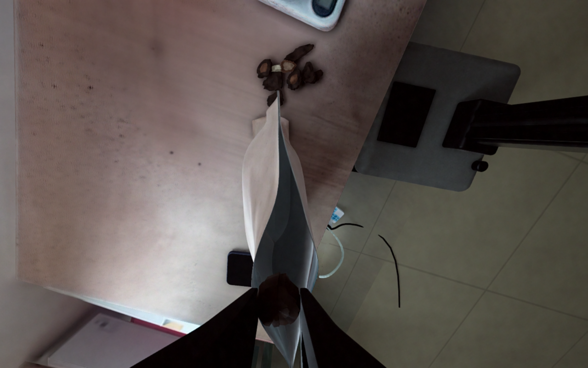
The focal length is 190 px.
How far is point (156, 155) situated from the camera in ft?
1.01

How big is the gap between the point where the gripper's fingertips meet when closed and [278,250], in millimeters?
161

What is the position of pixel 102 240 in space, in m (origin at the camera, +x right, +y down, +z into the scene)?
(-0.355, 0.104, 0.350)

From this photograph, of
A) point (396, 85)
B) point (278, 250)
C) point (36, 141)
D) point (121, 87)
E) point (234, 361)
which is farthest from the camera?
point (396, 85)

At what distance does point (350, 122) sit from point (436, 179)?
64.4 centimetres

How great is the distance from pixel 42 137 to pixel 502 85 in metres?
1.20

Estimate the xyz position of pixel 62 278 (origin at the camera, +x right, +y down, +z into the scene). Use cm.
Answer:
(-45.5, 18.5, 37.2)

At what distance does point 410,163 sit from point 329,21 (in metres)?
0.63

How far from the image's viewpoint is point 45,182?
1.052 ft

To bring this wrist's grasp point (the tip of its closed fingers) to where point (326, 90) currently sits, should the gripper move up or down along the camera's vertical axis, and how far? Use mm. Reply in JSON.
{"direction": "up", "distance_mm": 190}

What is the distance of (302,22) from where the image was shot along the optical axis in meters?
0.26

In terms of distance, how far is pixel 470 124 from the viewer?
1.970 feet

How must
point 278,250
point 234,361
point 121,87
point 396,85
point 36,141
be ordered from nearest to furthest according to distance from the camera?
1. point 234,361
2. point 278,250
3. point 121,87
4. point 36,141
5. point 396,85

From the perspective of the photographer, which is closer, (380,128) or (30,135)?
(30,135)

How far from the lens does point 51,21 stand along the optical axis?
0.853 ft

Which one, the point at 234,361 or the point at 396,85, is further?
the point at 396,85

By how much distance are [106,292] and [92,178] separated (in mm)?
239

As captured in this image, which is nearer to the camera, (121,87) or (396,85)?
(121,87)

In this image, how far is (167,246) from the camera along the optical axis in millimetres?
354

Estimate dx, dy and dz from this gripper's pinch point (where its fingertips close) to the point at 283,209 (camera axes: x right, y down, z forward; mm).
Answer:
(-11, -10, 214)

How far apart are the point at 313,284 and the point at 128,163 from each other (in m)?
0.36

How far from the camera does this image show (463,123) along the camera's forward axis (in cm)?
62.6

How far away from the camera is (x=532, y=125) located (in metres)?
0.45

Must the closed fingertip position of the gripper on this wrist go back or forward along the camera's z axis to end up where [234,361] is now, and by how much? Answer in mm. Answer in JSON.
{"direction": "back", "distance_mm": 20}

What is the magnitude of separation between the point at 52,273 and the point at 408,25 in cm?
75.0

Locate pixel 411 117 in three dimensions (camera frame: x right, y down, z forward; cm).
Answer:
(41.6, -23.3, 67.0)

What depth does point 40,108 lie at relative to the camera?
289 millimetres
